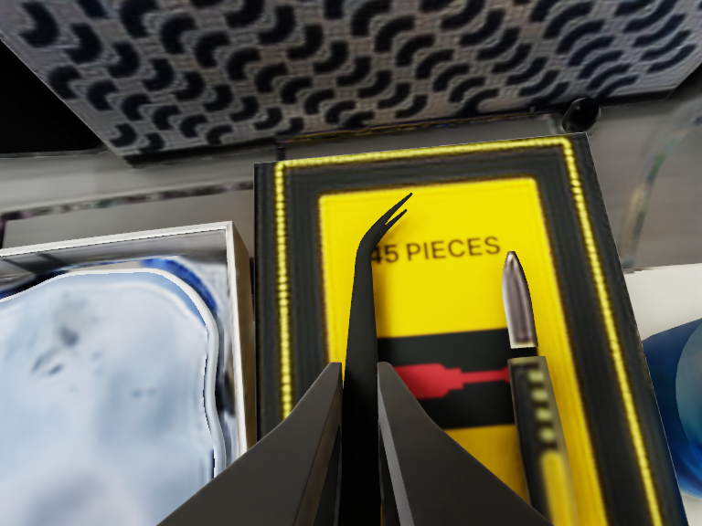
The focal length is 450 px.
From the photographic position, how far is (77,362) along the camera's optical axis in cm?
13.4

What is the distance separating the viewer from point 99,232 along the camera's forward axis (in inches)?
7.05

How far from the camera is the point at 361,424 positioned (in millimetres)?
107

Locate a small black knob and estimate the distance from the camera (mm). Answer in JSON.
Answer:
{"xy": [590, 109], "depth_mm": 174}

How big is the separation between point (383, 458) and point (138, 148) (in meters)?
0.15

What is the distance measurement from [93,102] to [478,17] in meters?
0.12

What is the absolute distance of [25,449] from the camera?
12.8 cm

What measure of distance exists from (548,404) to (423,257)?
5.0cm

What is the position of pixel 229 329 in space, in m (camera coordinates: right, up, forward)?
(-0.040, -0.022, 0.149)

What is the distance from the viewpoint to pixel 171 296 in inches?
5.60

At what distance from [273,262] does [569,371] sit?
0.288 feet

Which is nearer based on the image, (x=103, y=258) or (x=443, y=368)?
(x=443, y=368)

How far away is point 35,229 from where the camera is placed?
7.09 inches

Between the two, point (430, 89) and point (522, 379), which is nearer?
point (522, 379)

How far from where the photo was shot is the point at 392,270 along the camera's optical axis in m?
0.13

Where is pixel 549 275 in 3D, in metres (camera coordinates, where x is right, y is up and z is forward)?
(0.057, -0.004, 0.129)

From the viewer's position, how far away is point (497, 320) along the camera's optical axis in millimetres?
125
